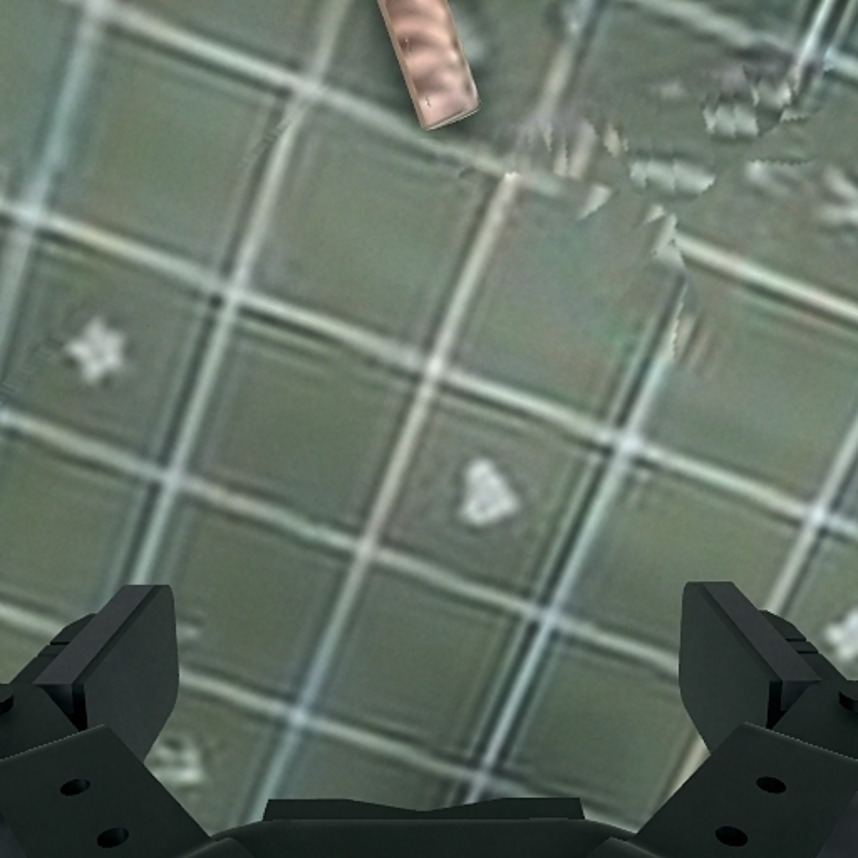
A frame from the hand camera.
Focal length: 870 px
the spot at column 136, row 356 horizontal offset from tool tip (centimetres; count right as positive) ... -7
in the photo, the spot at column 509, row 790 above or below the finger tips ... below
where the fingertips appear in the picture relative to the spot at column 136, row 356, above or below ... below
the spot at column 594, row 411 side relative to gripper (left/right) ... right
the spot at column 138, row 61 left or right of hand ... left
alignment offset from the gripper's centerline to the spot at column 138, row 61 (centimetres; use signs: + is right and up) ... [-6, 11]
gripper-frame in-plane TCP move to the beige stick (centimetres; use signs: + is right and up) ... [0, 10]
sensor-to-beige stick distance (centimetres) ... 18
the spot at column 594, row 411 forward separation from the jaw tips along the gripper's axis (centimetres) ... 6
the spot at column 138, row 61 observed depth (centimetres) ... 19
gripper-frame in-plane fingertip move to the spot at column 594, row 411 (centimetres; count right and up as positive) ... [4, 3]
